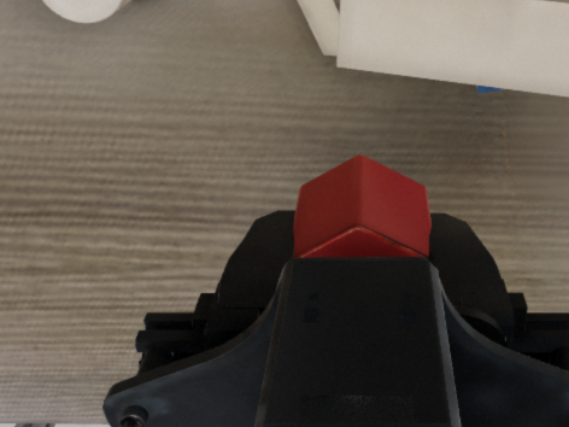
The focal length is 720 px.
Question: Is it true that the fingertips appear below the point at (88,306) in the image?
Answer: no

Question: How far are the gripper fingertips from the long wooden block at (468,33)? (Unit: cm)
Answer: 7.2

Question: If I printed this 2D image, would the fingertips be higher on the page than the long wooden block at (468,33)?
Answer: no

